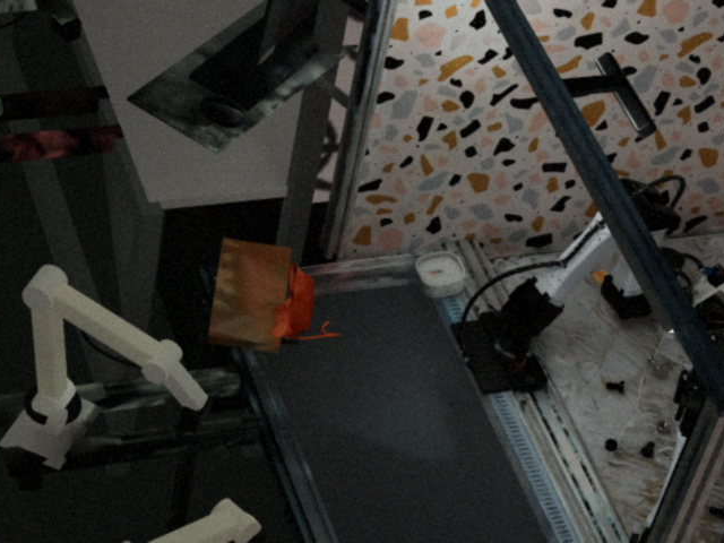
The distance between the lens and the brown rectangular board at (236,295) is 4.48 metres.
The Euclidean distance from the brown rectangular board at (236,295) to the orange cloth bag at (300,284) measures 0.14 metres.
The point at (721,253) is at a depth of 4.82 metres.
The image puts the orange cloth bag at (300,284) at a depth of 4.55 metres.
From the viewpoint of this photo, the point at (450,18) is 4.32 metres away.
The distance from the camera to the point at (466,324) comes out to 4.54 metres.
